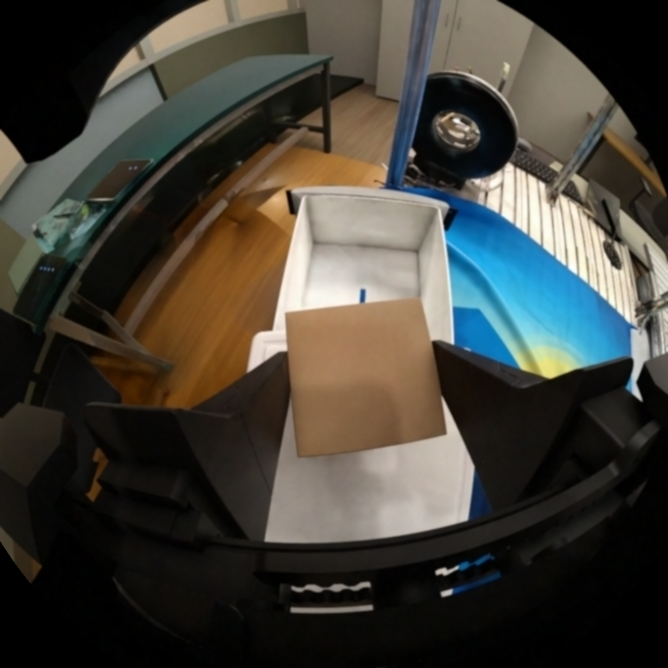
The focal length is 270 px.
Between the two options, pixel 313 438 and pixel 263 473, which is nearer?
pixel 263 473

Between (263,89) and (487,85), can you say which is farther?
(263,89)

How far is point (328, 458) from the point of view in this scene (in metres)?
0.165

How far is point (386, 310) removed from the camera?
4.35 inches

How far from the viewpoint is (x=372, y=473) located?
0.160m

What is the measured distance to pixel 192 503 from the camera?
0.040 metres

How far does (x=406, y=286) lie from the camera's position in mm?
311

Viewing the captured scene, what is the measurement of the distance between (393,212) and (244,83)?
1.206 metres

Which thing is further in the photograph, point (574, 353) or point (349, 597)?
point (574, 353)

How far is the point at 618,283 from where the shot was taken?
438 millimetres

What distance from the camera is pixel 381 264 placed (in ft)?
1.056

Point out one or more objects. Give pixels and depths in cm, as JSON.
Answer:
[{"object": "brown cube", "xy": [353, 356], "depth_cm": 10.5}]

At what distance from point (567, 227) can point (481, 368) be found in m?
0.771

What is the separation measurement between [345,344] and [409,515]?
5.28 inches

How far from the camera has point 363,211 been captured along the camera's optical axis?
27.3cm

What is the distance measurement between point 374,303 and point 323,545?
9.1 cm

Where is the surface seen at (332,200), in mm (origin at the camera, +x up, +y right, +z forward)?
(140, -2, 261)

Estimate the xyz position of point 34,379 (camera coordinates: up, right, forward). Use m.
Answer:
(-0.184, -1.195, 0.590)
